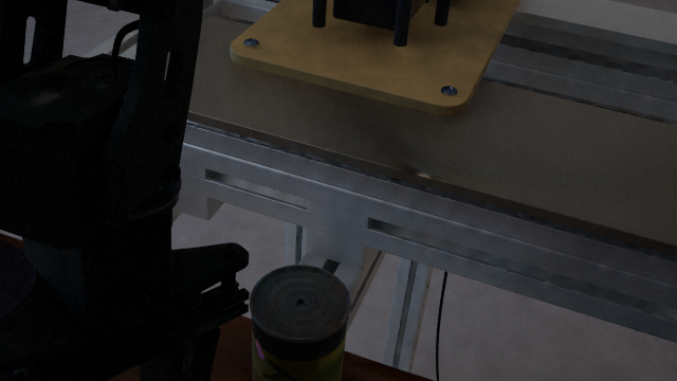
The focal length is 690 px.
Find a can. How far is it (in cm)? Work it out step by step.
Pixel: (292, 319)
Edges: (251, 322), (346, 322)
Size in the image = 346 − 251 = 95 px
Real size ≈ 3.9 cm
Distance = focal length × real size ÷ size in the image = 690 × 3.9 ÷ 95 = 28.3 cm
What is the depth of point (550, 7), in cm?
49.0
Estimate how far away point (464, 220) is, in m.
0.364
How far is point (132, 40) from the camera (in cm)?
52.1
